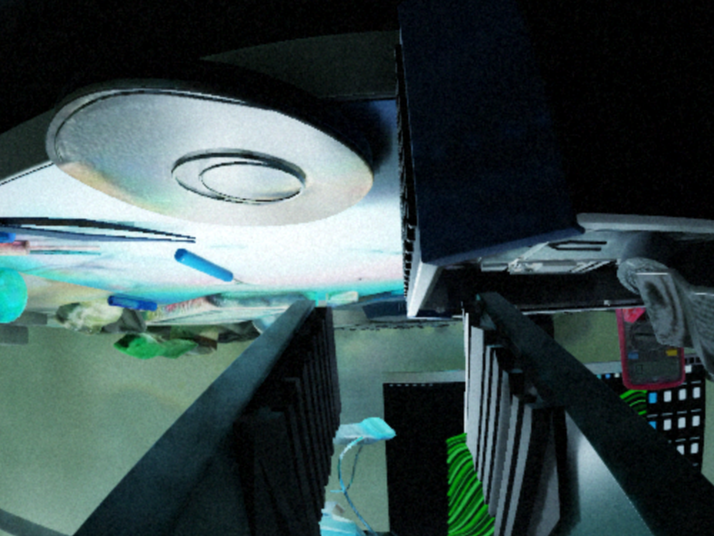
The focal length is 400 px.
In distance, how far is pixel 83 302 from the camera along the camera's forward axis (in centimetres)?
37.8

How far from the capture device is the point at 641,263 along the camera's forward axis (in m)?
0.086

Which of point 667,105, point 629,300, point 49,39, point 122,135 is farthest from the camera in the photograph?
point 49,39

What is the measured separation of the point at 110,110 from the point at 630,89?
9.0 centimetres

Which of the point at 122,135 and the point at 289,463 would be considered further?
the point at 122,135

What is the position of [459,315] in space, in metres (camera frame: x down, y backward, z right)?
(0.018, -0.150, 0.039)

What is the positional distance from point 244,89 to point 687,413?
58.6 cm

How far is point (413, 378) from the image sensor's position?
529 millimetres

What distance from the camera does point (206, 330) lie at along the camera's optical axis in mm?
582

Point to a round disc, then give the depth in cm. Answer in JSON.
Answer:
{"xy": [173, 112], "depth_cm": 7.5}

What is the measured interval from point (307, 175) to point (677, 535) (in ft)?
0.362

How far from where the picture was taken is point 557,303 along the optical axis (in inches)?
5.69

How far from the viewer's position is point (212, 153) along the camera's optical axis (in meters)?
0.093

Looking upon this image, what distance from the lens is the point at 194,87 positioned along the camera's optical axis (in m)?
0.068

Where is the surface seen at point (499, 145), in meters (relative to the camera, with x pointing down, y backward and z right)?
(-0.014, -0.043, 0.016)

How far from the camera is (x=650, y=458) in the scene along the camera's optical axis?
22 mm

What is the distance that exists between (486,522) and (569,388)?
1.820 feet
